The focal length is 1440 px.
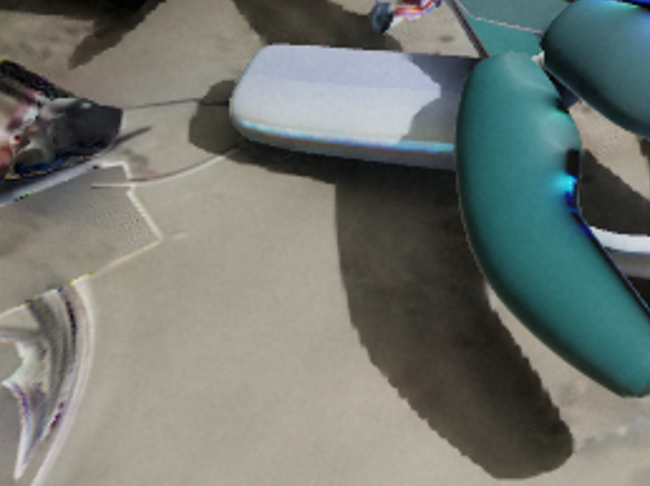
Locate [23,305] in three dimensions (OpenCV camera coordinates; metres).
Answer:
(-0.074, 0.015, 0.353)

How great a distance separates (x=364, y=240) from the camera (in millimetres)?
340

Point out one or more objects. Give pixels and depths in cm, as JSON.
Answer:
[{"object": "white magnifier", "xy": [399, 114], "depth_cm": 33.5}, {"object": "green handled needle nose pliers", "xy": [550, 240], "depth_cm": 28.4}]

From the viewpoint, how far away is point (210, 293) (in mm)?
341

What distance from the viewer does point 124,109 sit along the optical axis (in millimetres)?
391

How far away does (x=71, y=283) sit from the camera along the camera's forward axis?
0.354 m

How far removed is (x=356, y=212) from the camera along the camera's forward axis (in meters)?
0.347

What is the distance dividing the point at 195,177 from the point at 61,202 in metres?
0.036

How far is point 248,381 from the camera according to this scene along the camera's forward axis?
0.322m

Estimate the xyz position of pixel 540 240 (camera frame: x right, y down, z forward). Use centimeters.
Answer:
(4.2, -0.1, 28.4)

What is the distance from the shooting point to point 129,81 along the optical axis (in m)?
0.398

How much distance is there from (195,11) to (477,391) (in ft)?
0.521

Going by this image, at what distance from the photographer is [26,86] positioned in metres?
0.407
